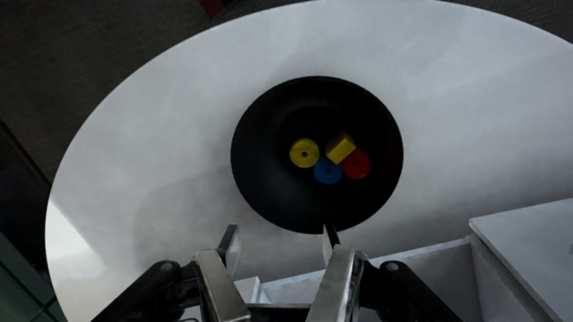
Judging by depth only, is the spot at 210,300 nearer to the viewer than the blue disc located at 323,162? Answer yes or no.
Yes.
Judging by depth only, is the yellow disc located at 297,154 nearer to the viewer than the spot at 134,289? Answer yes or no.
No.
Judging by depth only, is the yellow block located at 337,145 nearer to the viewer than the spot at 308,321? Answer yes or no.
No.
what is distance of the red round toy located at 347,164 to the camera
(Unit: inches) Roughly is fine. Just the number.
12
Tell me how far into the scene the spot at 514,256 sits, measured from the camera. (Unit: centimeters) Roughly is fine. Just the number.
23
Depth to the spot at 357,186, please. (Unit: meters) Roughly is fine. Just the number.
0.32
